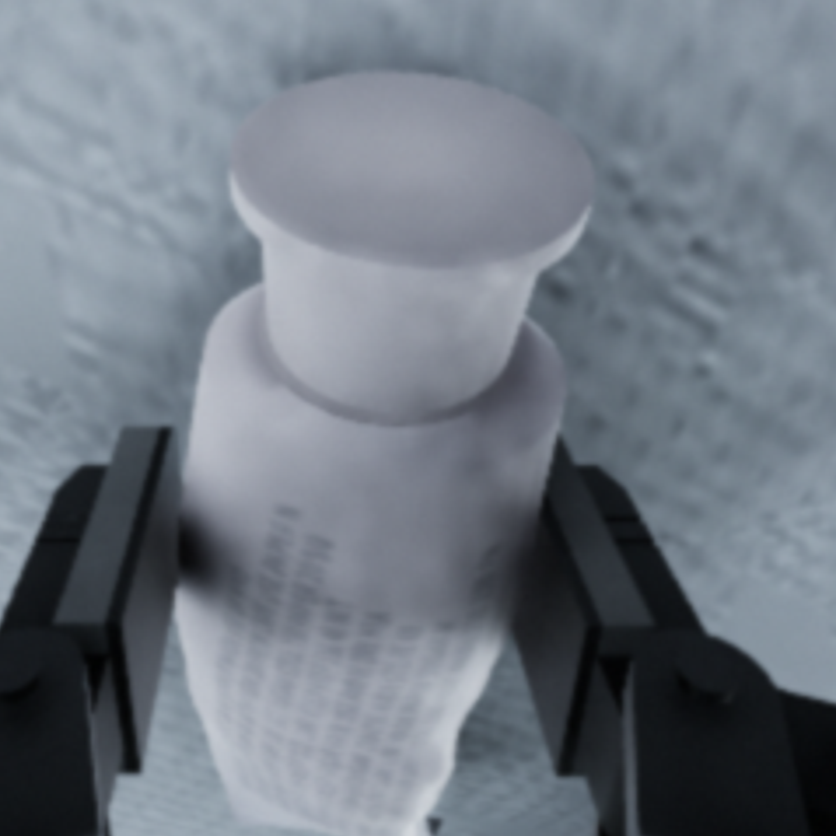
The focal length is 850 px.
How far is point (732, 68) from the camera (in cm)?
9.7
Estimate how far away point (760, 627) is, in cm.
17.2
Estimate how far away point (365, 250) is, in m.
0.06
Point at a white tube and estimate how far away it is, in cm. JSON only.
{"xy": [358, 704], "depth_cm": 11.1}
